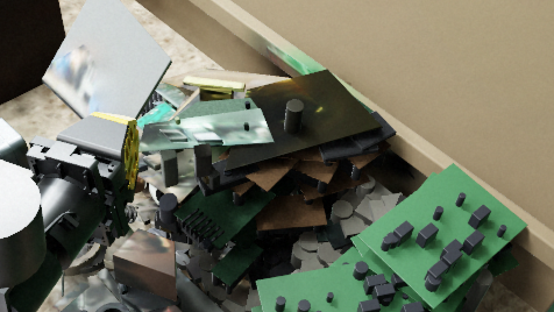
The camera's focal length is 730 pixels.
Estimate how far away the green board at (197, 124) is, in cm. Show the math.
Actual span: about 14.0 cm
Endpoints: (143, 128), (265, 120)
Span in pixels = sqrt((265 - 143)^2 + (128 - 120)^2) = 122 px
Depth = focal length * actual span / span in pixels = 730 * 14.0 / 122 = 83.8 cm
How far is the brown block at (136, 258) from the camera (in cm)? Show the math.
Actual span: about 7.1 cm
Endpoints: (115, 251), (176, 271)
Span in pixels = sqrt((176 - 115)^2 + (271 - 251)^2) = 64 px
Depth = focal length * actual span / span in pixels = 730 * 7.1 / 64 = 81.0 cm
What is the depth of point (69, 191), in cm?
55.8
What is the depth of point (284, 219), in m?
0.854
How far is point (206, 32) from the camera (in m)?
1.114
